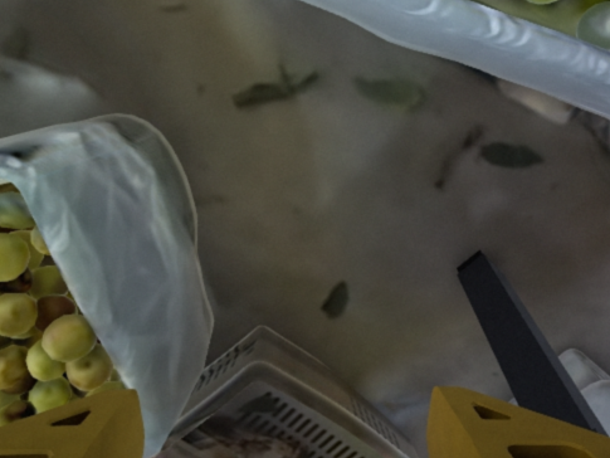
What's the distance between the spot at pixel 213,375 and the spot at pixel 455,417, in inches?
24.7 inches
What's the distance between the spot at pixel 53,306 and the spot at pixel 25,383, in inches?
3.4 inches
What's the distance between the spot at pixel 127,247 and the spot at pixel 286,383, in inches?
9.9 inches
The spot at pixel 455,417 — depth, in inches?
3.1 inches
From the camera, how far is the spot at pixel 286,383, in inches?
23.0 inches
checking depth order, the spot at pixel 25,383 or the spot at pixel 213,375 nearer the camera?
the spot at pixel 25,383
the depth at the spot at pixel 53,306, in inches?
16.5 inches
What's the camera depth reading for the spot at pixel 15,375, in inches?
17.2 inches
